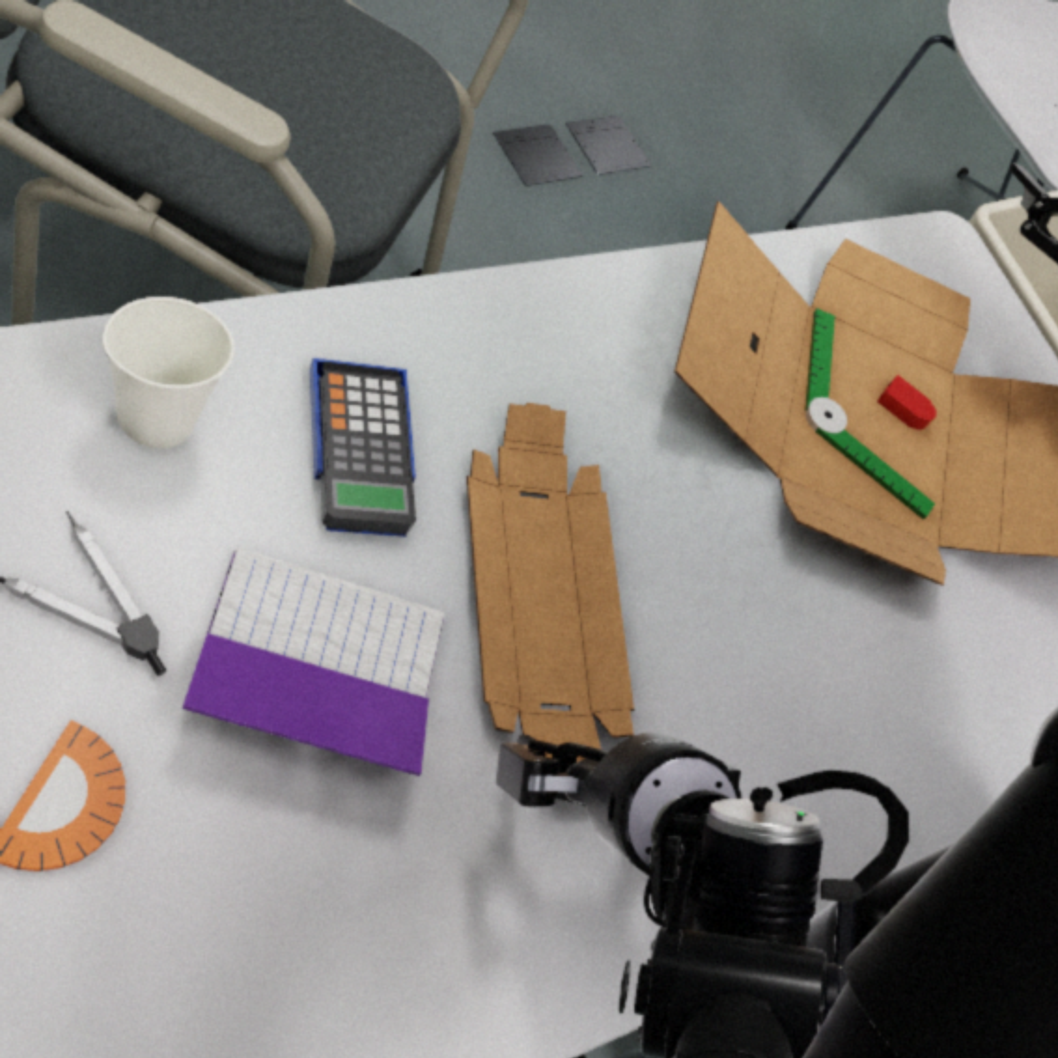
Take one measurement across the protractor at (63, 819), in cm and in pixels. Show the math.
Physical span ≈ 8.7 cm
Opposite edges: (30, 871), (109, 747)
Span in the image = sqrt((109 - 30)^2 + (871 - 747)^2) = 147 px
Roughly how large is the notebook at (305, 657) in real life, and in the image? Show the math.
Physical span ≈ 14.9 cm
Opposite edges: (209, 627), (426, 695)
Span in the image = sqrt((426 - 209)^2 + (695 - 627)^2) = 227 px
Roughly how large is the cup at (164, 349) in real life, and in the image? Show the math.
Physical span ≈ 10.1 cm
Opposite edges: (120, 427), (192, 302)
Span in the image = sqrt((192 - 120)^2 + (427 - 302)^2) = 144 px
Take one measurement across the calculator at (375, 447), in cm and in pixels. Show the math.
Physical span ≈ 6.5 cm
Opposite edges: (320, 447), (410, 447)
Span in the image = 410 - 320 = 90 px
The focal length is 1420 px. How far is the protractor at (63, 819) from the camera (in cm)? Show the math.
Distance from the camera = focal length * physical span / span in the image = 1420 * 8.7 / 147 = 84.0 cm
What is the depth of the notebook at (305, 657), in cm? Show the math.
Distance from the camera = focal length * physical span / span in the image = 1420 * 14.9 / 227 = 93.2 cm
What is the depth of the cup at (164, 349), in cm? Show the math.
Distance from the camera = focal length * physical span / span in the image = 1420 * 10.1 / 144 = 99.6 cm
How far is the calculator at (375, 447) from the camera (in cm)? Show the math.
Distance from the camera = focal length * physical span / span in the image = 1420 * 6.5 / 90 = 102.6 cm
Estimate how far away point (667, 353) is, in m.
1.206
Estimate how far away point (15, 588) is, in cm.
88.8
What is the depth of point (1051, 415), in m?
1.286
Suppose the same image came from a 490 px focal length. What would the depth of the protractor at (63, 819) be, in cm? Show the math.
Distance from the camera = focal length * physical span / span in the image = 490 * 8.7 / 147 = 29.0 cm
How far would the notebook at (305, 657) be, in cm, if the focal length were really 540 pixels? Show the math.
Distance from the camera = focal length * physical span / span in the image = 540 * 14.9 / 227 = 35.4 cm
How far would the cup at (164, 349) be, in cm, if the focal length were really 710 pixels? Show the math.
Distance from the camera = focal length * physical span / span in the image = 710 * 10.1 / 144 = 49.8 cm
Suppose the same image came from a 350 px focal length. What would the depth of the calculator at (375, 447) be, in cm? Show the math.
Distance from the camera = focal length * physical span / span in the image = 350 * 6.5 / 90 = 25.3 cm
